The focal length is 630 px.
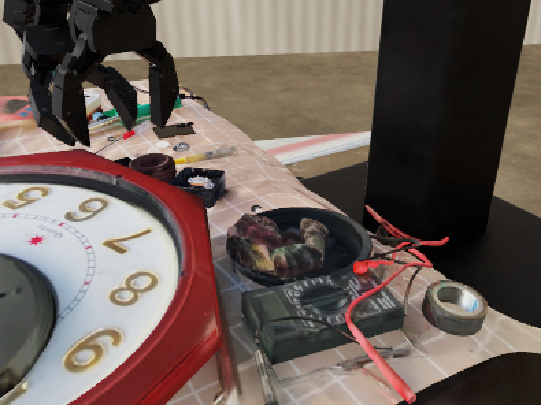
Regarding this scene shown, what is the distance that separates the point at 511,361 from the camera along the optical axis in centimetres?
87.8

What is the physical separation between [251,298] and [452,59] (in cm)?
51.5

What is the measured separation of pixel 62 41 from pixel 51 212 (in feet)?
1.070

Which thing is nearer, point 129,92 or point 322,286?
point 322,286

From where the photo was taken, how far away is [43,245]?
0.579 meters

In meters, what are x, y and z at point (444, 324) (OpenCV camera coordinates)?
(0.155, 0.109, 0.556)

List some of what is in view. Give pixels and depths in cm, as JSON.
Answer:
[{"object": "grey tape roll", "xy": [437, 296], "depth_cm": 58.7}, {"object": "patterned cloth rag", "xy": [266, 246], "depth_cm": 62.4}, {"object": "dark multimeter", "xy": [330, 309], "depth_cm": 53.5}]

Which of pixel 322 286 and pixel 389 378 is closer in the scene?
pixel 389 378

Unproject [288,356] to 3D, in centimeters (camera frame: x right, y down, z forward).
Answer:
(1.5, 12.6, 51.3)

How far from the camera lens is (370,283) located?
569 millimetres

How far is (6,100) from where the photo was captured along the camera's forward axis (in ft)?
3.259

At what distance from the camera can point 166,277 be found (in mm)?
539

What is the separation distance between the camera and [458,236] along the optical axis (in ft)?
3.503

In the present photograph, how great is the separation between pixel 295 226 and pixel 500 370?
397 millimetres

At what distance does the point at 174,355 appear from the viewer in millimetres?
456

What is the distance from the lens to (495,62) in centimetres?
93.3

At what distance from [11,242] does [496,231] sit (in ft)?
2.750

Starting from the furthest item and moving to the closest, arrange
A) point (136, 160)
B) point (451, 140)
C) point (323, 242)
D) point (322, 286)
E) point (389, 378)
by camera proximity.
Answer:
1. point (451, 140)
2. point (136, 160)
3. point (323, 242)
4. point (322, 286)
5. point (389, 378)
